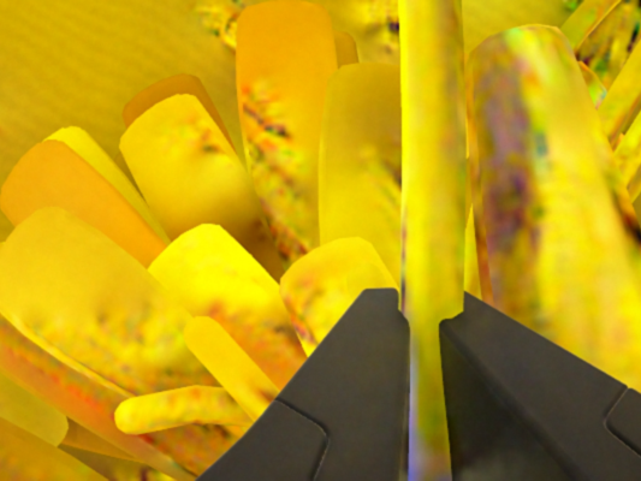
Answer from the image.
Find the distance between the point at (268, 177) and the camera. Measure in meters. Around 0.238 meters.
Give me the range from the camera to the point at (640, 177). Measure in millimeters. It's about 206 millimeters away.
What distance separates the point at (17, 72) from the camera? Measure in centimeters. 29.7 centimeters from the camera.
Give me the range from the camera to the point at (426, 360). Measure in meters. That's 0.093 meters.
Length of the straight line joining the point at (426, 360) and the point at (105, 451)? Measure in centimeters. Approximately 16.0 centimeters.
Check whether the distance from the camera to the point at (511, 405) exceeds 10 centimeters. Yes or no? no
